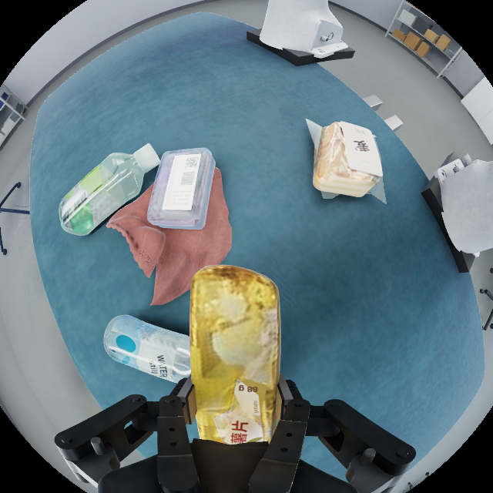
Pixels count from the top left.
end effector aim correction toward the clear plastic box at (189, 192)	0.049 meters to the left, then 0.160 meters up
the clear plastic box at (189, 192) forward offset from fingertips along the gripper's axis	0.045 meters
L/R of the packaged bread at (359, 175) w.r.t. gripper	right
